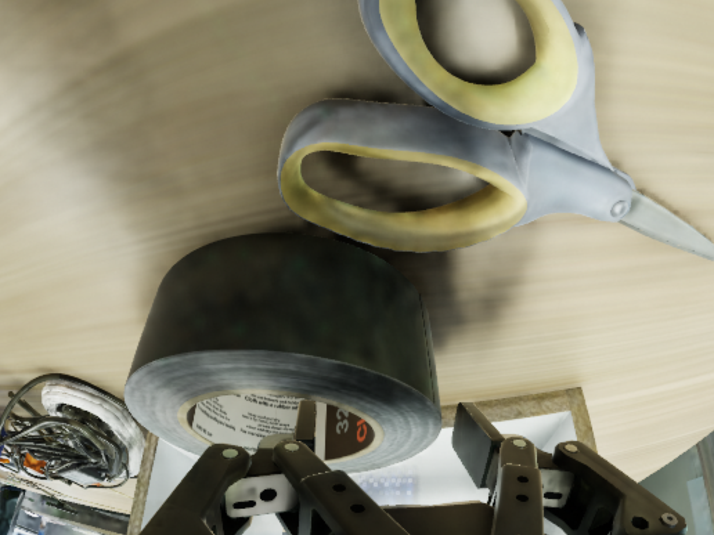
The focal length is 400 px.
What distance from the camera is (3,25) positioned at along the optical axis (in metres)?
0.069

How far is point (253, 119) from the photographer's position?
0.105 m

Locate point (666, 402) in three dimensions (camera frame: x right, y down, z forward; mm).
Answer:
(274, 105, 262)

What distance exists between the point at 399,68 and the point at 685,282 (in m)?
0.178

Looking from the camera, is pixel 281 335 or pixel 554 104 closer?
pixel 554 104

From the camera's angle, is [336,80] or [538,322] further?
[538,322]

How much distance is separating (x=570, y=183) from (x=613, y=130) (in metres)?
0.026

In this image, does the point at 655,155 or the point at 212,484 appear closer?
the point at 212,484

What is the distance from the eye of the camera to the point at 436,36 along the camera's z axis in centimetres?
9.0

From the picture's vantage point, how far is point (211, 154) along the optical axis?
112mm

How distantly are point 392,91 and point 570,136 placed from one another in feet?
0.163

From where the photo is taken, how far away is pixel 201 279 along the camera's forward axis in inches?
4.86

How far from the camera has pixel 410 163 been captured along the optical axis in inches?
4.63

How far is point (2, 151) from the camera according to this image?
99mm

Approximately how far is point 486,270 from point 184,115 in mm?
119

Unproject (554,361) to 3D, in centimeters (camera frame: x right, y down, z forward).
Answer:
(11.2, 4.9, 20.2)

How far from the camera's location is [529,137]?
98 mm
